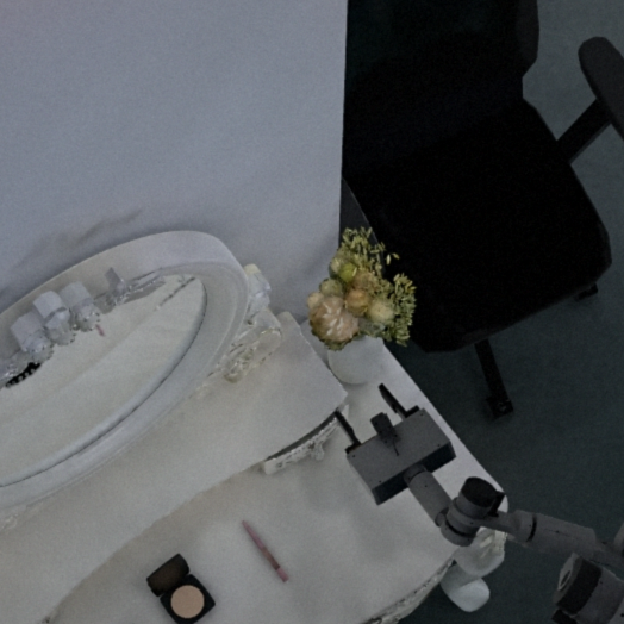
What's the camera depth reading for the black makeup compact at 179,592? Reply in plain English.
That's 2.90 metres.

distance camera the small white drawer at 304,444
Reply in plain English.
2.92 metres or so.

How far away from the viewer does the oval mirror at 169,338 sit? Reply in plain English.
It's 2.64 metres away.

How far is the point at 403,93 from where the picture was taken? Reply in plain English.
It's about 3.35 metres away.

What depth would a depth sensor at the camera report for the point at 619,344? Reply in plain English.
Its depth is about 3.85 metres.

Which is at a greater distance from the camera, the point at 450,362 or the point at 363,571? Reply in plain English.
The point at 450,362 sits farther back.

